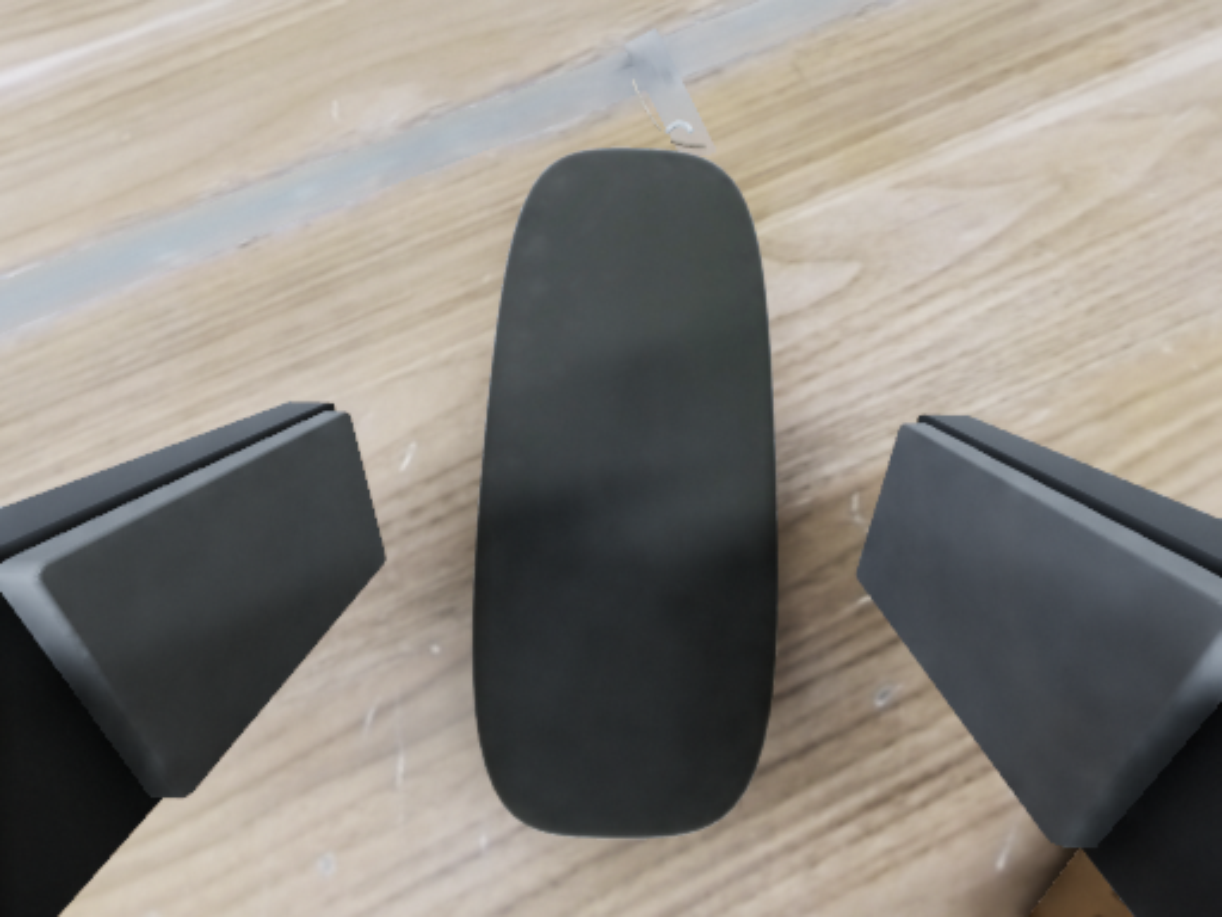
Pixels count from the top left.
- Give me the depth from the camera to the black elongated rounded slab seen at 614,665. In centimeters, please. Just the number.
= 8.2
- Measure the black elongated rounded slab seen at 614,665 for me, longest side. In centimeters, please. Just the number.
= 15.3
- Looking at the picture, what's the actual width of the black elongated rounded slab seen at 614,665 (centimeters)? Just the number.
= 6.2
